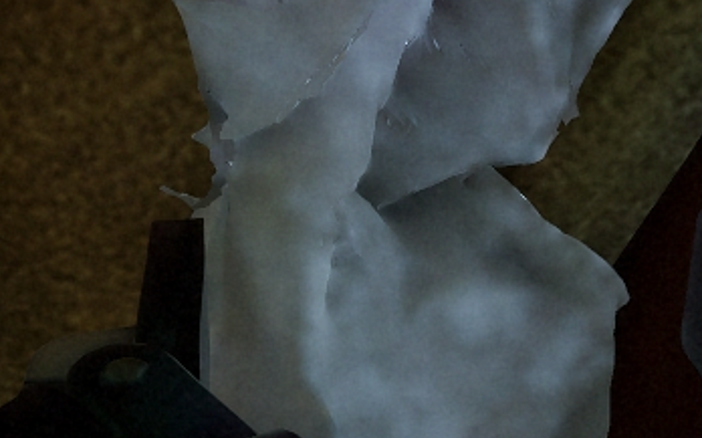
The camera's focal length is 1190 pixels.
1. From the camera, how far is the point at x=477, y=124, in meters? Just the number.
0.199
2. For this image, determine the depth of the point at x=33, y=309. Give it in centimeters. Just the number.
23.4
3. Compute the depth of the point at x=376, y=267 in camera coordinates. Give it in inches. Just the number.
7.6
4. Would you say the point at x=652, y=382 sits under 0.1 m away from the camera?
no
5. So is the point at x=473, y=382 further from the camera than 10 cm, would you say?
yes
